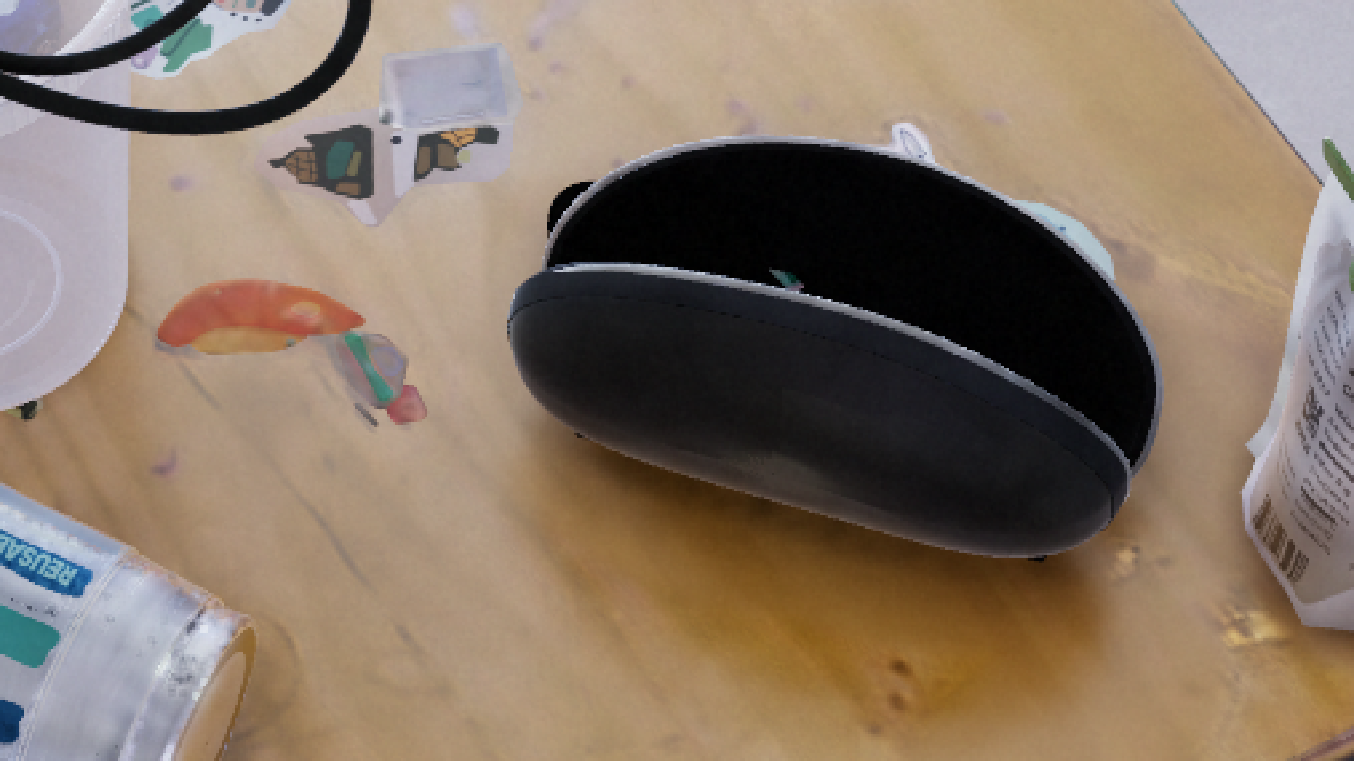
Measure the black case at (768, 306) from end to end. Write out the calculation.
Actual span ~ 16.4 cm
Opposite edges: (547, 243), (1158, 419)
Apparent span = sqrt((1158 - 547)**2 + (419 - 243)**2) = 636 px
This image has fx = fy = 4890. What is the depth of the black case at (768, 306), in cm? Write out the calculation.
Depth = focal length * actual span / apparent span = 4890 * 16.4 / 636 = 126.1 cm
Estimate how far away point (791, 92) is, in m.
1.328
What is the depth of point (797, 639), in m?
1.225
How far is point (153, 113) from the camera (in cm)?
104.1
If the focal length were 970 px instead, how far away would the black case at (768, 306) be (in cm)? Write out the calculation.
Depth = focal length * actual span / apparent span = 970 * 16.4 / 636 = 25.0 cm
